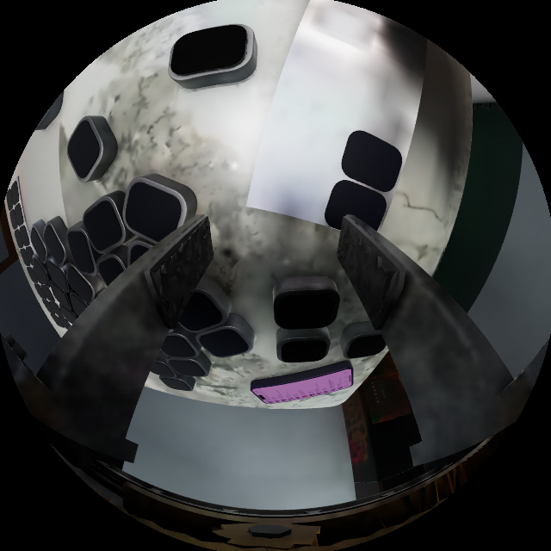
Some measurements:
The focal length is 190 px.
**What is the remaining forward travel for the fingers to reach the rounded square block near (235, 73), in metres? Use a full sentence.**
The approach depth from the fingertips to the rounded square block near (235, 73) is about 0.048 m.

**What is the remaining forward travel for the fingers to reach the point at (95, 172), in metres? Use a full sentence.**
The approach depth from the fingertips to the point at (95, 172) is about 0.046 m.

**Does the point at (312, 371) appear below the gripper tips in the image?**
Yes.

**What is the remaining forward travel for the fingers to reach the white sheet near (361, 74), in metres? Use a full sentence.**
The approach depth from the fingertips to the white sheet near (361, 74) is about 0.063 m.

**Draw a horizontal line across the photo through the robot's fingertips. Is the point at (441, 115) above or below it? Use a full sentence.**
In the photo, the point at (441, 115) is above the robot's fingertips.

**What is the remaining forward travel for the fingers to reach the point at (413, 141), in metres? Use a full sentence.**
The approach depth from the fingertips to the point at (413, 141) is about 0.065 m.

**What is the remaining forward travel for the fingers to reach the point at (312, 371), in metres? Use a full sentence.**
The approach depth from the fingertips to the point at (312, 371) is about 0.056 m.

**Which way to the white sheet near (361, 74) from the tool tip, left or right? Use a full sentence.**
Relative to the gripper, the white sheet near (361, 74) is on the right.

